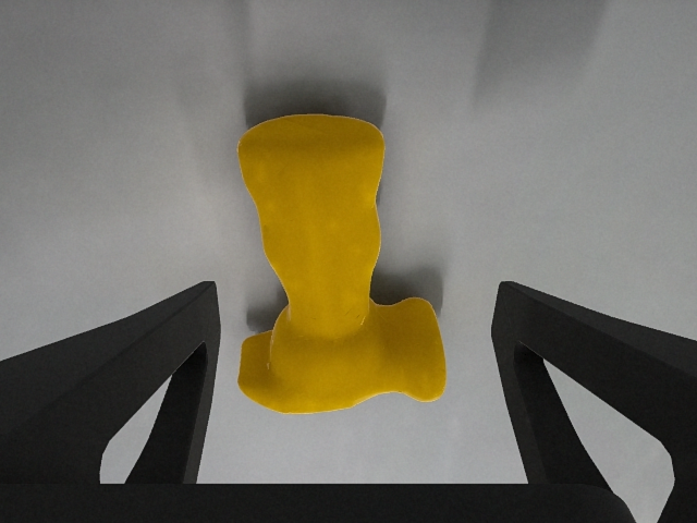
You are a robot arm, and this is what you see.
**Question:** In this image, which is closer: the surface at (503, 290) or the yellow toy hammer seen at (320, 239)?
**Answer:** the surface at (503, 290)

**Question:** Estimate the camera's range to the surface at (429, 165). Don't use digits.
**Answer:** one hundred eighty-two millimetres

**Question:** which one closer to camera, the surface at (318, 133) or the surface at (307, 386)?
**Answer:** the surface at (318, 133)

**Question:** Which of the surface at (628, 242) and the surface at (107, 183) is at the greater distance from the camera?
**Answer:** the surface at (628, 242)

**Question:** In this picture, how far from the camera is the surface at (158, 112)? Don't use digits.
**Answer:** one hundred sixty-one millimetres

